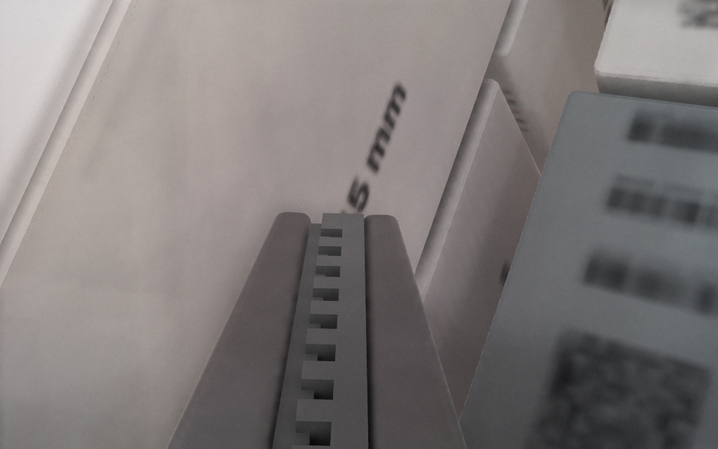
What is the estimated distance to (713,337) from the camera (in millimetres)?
107

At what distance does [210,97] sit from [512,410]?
0.244 feet

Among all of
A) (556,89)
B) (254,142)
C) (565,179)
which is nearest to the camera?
(254,142)

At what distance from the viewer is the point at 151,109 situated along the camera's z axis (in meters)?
0.065

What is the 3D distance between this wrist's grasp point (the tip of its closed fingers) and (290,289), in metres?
0.020

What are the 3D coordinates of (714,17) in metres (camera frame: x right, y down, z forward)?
(0.062, -0.036, 0.122)

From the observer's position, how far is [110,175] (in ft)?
0.207

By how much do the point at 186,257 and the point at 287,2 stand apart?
1.20 inches

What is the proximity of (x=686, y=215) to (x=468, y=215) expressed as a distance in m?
0.041

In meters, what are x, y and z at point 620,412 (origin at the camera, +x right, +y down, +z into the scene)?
(0.041, 0.029, 0.109)

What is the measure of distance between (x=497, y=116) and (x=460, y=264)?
0.031 m

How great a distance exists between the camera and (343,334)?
47mm

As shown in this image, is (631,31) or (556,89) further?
(556,89)

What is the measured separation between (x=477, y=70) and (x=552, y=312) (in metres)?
0.046

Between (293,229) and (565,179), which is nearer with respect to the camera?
(293,229)

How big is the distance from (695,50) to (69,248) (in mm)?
108

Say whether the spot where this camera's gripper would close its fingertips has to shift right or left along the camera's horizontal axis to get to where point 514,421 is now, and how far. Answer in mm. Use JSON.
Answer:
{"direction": "right", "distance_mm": 28}

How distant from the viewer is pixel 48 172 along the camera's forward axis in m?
0.058

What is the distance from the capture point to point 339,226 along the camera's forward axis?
0.213 ft

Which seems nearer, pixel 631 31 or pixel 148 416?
pixel 148 416

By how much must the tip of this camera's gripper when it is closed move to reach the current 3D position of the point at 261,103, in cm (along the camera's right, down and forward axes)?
(-0.8, -2.4, 0.6)

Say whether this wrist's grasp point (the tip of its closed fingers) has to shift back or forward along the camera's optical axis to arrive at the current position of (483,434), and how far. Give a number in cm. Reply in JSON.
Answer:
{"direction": "forward", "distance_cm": 4.3}

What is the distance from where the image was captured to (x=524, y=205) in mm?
171

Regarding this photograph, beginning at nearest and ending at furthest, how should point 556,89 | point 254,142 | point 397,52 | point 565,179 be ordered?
point 254,142, point 397,52, point 565,179, point 556,89

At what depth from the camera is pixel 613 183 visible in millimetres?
122

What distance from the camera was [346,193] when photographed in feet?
0.324

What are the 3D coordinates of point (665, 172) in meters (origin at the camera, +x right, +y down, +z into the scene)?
(0.052, -0.009, 0.119)
